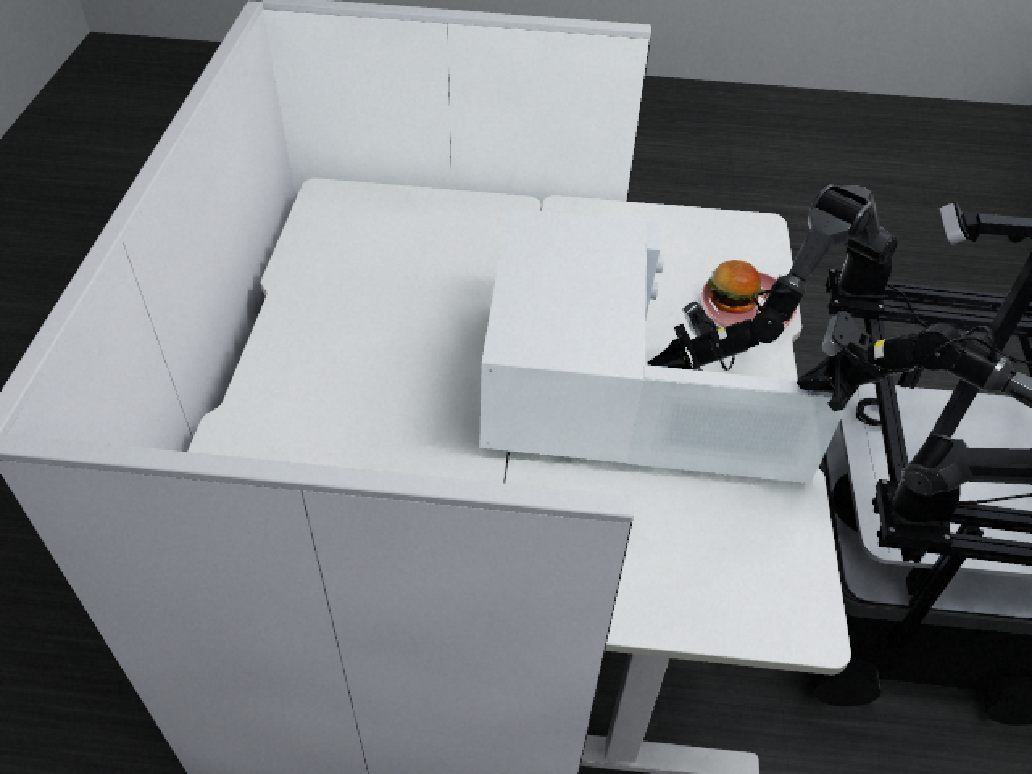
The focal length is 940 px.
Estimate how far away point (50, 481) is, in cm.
125.3
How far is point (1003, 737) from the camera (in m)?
2.218
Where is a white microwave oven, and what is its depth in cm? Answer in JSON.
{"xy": [571, 286], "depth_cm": 173.5}
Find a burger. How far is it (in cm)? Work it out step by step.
Pixel: (732, 287)
Edges: (732, 259), (738, 314)
Apparent span = √((738 − 732)² + (314 − 259)²) = 55 px
Physical span ≈ 11.9 cm
Distance = focal length × physical span ÷ apparent span = 940 × 11.9 ÷ 55 = 203.4 cm
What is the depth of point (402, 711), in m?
1.694
